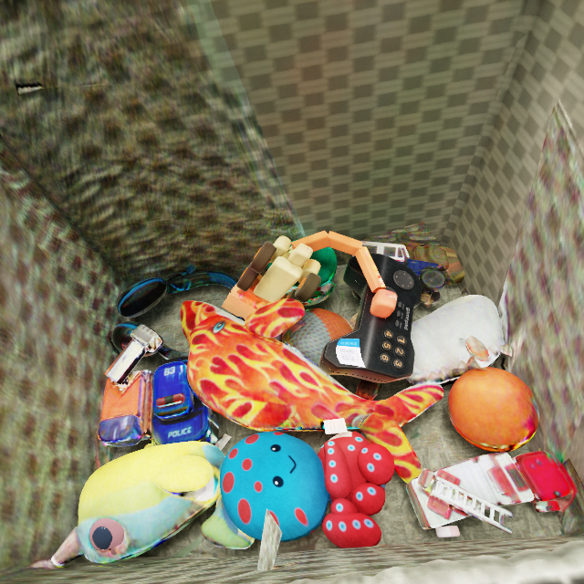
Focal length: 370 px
Is pixel 484,430 more than 700 millimetres from where the picture was taken? Format: JSON

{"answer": false}

How far off is the yellow plush toy located at 155,505 from the orange plush toy located at 243,382 in millimetres? Format: JSON

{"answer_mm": 122}

what is distance of the orange ball located at 494,396 to the camera
(Unit: millimetres) Format: JSON

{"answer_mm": 327}

What distance is the toy fire engine located at 434,497 from the camera at in millimetres? Format: JSON

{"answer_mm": 312}

I need to know if the yellow plush toy located at 155,505 is closer than 500 millimetres to the camera. Format: JSON

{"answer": true}

Please report the distance between the lens and pixel 496,370. (Unit: millimetres) Format: JSON

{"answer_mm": 352}

How distant is the toy fire engine located at 434,497 from the orange toy vehicle located at 133,415 in millimetres? Format: JSON

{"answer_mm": 291}

